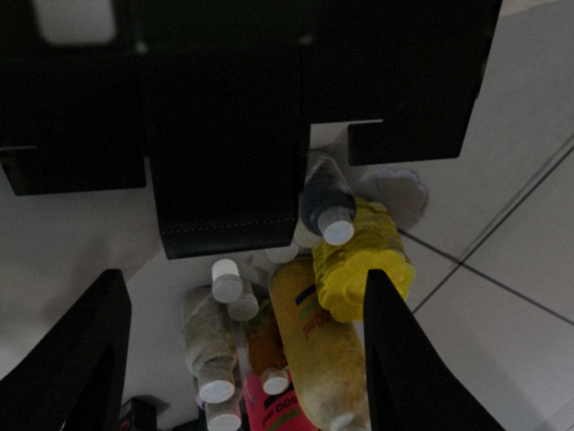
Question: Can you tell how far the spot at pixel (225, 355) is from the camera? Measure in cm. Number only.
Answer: 53.6

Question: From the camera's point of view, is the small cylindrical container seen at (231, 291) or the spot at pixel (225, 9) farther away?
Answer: small cylindrical container seen at (231, 291)

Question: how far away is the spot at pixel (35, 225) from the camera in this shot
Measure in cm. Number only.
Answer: 16.7

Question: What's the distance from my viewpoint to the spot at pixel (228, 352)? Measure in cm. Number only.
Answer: 53.8

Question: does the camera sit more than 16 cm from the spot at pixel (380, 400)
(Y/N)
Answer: N

